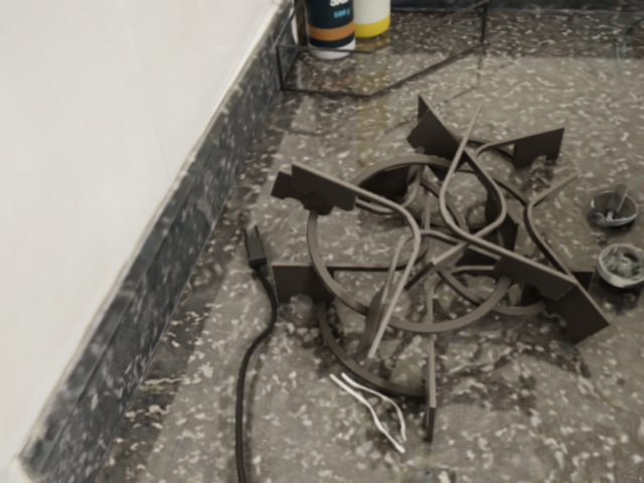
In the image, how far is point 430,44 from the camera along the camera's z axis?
0.877 m

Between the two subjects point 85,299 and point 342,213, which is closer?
point 85,299

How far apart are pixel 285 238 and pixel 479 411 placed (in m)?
0.244

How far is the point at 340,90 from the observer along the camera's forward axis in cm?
81.4

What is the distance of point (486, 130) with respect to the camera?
738mm

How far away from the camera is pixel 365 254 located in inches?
24.28

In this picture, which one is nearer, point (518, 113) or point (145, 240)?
point (145, 240)

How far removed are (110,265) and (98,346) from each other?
0.066 metres

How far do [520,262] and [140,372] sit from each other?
0.991ft

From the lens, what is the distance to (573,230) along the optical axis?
0.620 m

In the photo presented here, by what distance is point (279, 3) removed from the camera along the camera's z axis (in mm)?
831

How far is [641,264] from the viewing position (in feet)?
1.864

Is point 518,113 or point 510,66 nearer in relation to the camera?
point 518,113

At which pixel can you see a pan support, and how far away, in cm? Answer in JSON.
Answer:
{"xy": [579, 311], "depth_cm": 51.3}

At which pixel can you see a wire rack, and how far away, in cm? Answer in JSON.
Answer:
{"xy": [333, 93], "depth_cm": 80.3}

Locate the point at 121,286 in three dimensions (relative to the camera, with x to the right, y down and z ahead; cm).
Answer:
(-15.3, 3.4, 51.1)

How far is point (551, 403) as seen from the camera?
496 millimetres

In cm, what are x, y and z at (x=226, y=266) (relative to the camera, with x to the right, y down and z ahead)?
(-8.7, 2.3, 61.8)

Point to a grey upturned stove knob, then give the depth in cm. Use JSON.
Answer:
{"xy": [612, 267], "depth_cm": 56.4}

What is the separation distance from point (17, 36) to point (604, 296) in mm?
477
